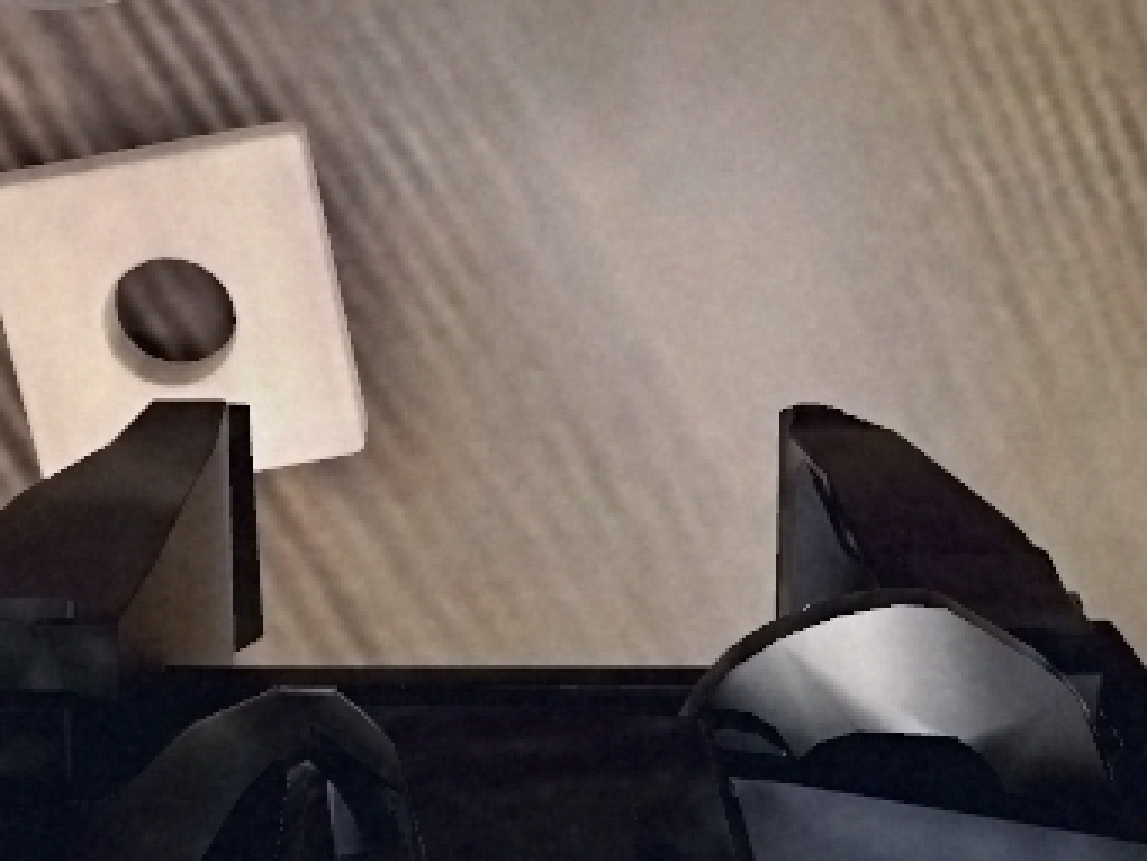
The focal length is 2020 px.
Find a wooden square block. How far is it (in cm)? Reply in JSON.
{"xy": [312, 403], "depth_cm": 26.3}
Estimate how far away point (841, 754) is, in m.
0.14
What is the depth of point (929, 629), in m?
0.13
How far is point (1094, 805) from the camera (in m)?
0.13
